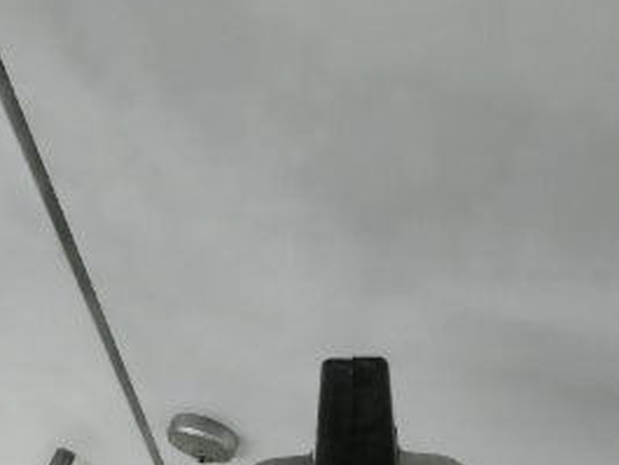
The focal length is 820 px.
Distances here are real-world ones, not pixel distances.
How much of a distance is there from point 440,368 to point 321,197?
0.201 feet

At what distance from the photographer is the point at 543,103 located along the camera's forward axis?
5.08 inches

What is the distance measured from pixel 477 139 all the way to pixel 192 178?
0.203 ft

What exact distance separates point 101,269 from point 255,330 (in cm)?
4.2

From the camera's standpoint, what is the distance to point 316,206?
16.6cm

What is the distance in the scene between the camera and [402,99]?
137mm

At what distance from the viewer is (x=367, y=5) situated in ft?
0.409

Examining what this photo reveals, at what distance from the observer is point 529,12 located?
11.7cm

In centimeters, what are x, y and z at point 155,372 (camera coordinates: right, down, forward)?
(-4.5, 4.1, 24.6)

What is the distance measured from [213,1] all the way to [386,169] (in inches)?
1.73

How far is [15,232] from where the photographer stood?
0.207 meters

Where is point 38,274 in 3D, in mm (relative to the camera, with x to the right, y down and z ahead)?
(-71, 11, 220)

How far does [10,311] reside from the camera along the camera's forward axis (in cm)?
24.1

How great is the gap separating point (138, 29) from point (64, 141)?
41mm

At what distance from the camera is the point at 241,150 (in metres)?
0.159

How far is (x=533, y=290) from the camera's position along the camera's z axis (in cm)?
16.6

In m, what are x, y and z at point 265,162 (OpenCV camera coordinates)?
(-0.008, -0.014, 0.160)
